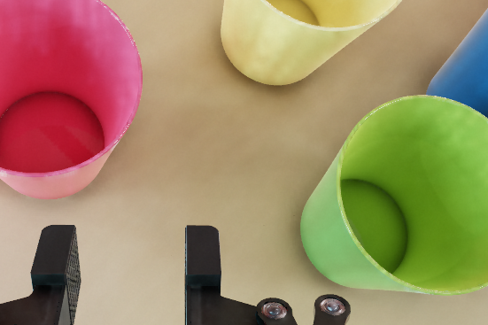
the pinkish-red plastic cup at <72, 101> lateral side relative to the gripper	Left
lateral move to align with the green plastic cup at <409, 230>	Right: 122 millimeters
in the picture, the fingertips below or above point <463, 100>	Below
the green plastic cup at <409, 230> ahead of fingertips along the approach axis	132 millimeters
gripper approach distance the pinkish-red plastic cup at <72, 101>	164 millimeters
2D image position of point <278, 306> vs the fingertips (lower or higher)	Lower
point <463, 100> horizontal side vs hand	Right
